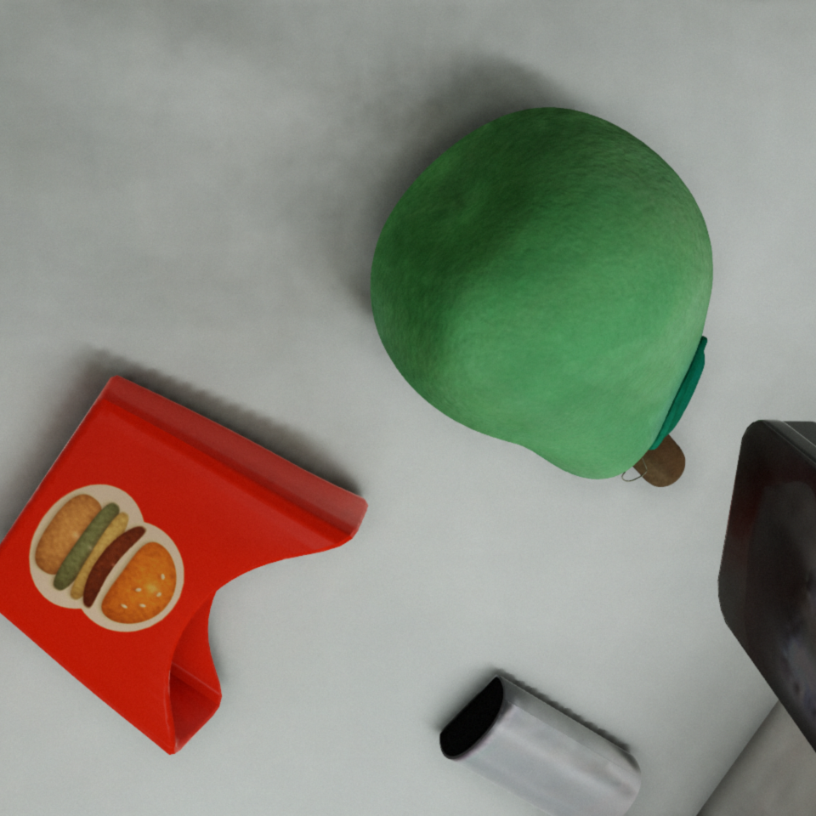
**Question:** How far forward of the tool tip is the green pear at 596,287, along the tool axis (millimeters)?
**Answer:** about 50 millimeters

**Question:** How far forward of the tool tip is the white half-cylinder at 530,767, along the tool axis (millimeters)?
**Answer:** about 96 millimeters

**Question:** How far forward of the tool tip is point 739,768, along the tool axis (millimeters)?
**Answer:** about 113 millimeters

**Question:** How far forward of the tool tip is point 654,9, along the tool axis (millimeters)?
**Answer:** about 111 millimeters

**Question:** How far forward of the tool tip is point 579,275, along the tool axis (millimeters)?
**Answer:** about 50 millimeters

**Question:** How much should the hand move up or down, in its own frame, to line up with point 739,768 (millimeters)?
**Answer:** 152 millimeters down

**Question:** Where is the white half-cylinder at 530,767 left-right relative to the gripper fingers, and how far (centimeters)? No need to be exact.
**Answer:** 5 centimeters to the right

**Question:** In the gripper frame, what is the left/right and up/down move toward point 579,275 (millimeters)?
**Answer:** 40 millimeters to the right; 11 millimeters up

